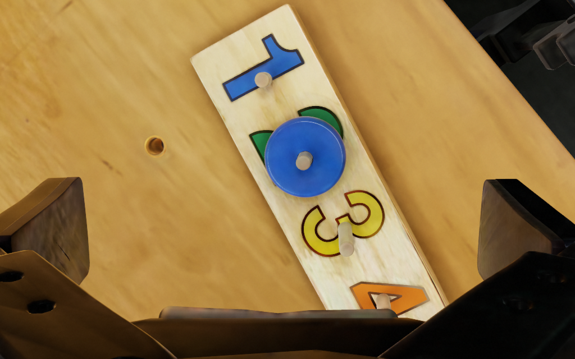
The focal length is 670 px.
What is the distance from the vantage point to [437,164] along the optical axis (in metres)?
0.33

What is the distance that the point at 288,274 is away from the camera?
34.3 centimetres

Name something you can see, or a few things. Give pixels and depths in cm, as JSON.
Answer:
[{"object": "blue disk", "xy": [311, 138], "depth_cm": 30.6}]

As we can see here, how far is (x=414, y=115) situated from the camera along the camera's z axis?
1.062 feet

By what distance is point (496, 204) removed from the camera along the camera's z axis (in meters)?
0.13

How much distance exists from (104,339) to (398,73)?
0.906ft

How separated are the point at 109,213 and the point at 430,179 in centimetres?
16.5

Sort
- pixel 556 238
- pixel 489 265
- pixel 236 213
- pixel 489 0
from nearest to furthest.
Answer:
pixel 556 238, pixel 489 265, pixel 236 213, pixel 489 0

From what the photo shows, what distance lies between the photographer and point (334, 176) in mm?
308

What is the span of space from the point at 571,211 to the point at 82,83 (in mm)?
250

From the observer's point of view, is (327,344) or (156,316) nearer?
(327,344)

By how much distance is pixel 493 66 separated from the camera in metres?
0.32

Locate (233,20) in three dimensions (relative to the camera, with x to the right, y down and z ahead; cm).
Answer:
(-2.6, -7.7, 32.1)

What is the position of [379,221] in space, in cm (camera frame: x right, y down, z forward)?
(4.5, 2.1, 32.2)

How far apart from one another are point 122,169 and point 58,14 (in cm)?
8.2

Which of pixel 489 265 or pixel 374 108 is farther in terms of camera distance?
pixel 374 108

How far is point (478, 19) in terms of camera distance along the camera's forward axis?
1060mm

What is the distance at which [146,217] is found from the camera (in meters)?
0.34
